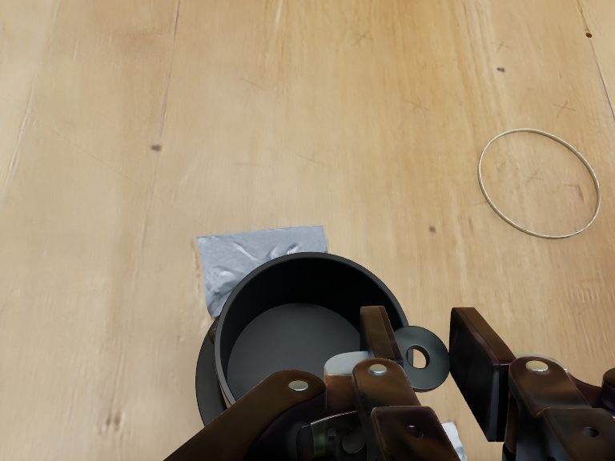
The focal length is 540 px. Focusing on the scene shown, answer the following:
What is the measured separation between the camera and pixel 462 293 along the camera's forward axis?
30.4 cm

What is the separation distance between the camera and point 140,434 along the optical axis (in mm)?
252

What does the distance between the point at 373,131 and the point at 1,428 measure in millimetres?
256

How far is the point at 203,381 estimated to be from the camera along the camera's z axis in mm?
262

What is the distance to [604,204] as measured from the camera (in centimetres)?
34.3

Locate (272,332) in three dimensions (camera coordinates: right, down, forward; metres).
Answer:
(-0.018, 0.052, 0.277)

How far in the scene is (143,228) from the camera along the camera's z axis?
298 millimetres

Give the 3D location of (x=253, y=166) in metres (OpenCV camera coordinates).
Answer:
(-0.032, -0.038, 0.324)

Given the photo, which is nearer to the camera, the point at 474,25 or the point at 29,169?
the point at 29,169

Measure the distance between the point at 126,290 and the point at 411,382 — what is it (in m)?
0.17

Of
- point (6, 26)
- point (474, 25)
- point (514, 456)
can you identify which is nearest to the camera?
point (514, 456)

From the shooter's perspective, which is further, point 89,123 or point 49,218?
point 89,123

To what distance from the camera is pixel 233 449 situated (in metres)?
0.09

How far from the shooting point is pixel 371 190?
326 mm

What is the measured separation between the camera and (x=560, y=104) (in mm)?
376

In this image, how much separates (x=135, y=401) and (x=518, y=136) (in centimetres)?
28.1

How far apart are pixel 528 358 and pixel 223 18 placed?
32.1cm

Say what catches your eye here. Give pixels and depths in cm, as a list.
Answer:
- thin ring (597,185): 34.5 cm
